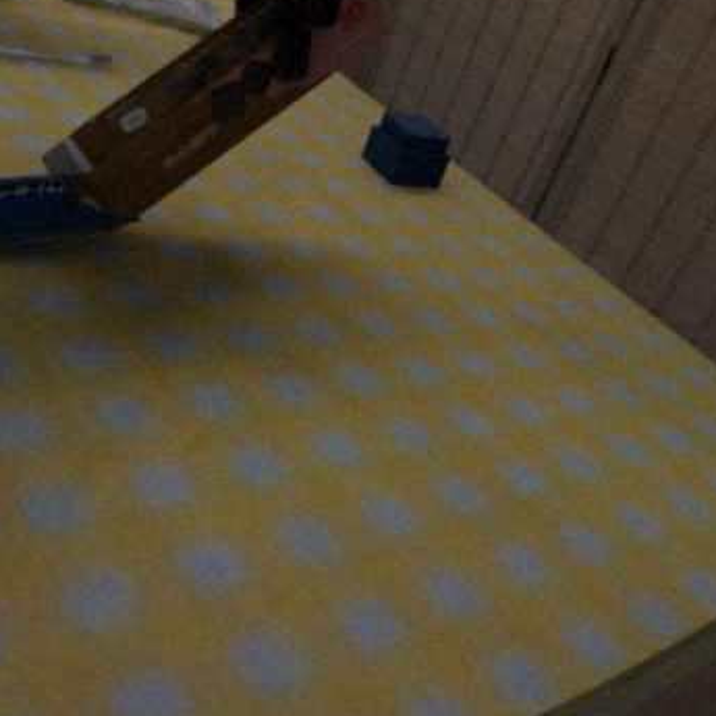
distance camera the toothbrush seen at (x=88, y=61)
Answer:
Relative to the camera, the toothbrush seen at (x=88, y=61) sits at a depth of 88.9 centimetres.
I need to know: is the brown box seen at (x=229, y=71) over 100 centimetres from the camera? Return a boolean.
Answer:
false
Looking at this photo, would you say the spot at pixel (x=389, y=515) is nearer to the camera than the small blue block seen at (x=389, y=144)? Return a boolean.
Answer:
true
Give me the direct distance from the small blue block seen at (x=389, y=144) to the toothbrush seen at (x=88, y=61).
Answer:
From the small blue block seen at (x=389, y=144) to the toothbrush seen at (x=88, y=61) it is 32.0 centimetres.
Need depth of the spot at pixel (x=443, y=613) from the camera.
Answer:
The estimated depth of the spot at pixel (x=443, y=613) from the camera is 44.3 centimetres.
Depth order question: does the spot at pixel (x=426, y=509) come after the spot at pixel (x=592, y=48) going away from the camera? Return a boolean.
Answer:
false
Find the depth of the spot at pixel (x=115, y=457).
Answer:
The camera is separated from the spot at pixel (x=115, y=457) by 45.6 centimetres.
